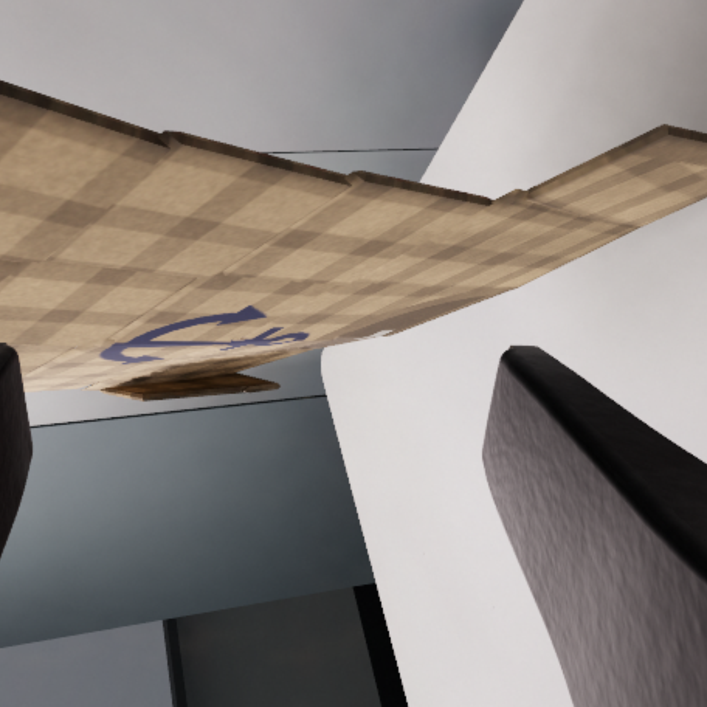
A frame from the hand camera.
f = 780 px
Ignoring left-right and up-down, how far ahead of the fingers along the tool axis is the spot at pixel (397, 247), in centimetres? 18 centimetres
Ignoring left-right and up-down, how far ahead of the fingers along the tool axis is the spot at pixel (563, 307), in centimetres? 33 centimetres
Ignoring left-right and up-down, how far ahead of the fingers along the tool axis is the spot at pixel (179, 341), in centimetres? 21 centimetres
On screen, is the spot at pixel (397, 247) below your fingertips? no
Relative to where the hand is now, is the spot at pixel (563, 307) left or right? right
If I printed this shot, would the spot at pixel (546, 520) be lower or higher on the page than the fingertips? lower
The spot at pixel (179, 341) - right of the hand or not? no
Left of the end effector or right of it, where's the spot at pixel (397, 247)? right
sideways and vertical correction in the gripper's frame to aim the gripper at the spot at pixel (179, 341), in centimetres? 3 centimetres left, 13 centimetres down
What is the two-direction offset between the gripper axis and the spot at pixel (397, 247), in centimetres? 6 centimetres right, 6 centimetres down
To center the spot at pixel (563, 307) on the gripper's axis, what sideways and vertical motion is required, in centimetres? 20 centimetres right, 18 centimetres down
